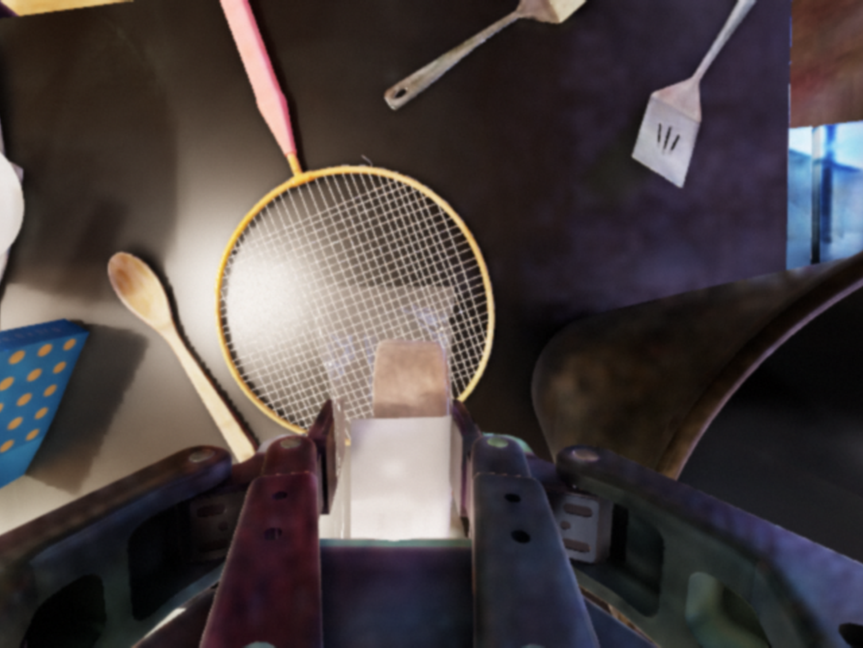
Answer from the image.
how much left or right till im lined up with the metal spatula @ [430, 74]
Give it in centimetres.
right by 3.8 cm
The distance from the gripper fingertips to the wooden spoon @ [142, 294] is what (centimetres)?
38.5 cm
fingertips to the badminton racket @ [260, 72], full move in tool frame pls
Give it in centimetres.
left by 12.8 cm / up by 25.3 cm / forward by 24.8 cm
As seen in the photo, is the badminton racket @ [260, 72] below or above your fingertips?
above
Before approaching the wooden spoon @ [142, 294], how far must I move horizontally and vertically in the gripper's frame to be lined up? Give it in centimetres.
left by 27.3 cm / up by 3.8 cm
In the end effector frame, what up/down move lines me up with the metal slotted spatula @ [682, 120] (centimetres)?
up by 20.8 cm
